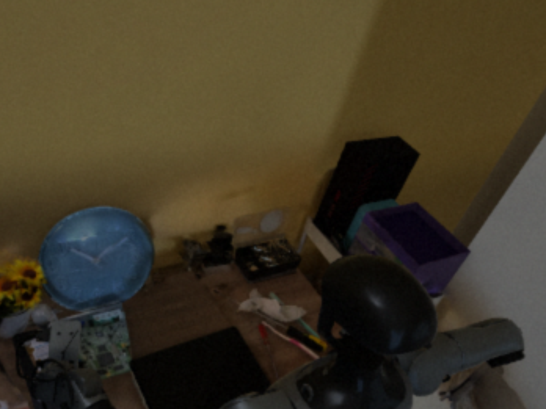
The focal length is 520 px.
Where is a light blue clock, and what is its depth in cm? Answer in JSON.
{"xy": [112, 270], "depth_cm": 114.6}
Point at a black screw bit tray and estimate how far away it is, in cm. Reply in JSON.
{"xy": [264, 231], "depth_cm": 137.2}
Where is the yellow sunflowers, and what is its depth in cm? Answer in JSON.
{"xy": [24, 276], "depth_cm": 99.7}
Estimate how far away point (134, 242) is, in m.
1.158
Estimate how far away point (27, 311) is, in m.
1.014
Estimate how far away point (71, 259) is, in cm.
109.2
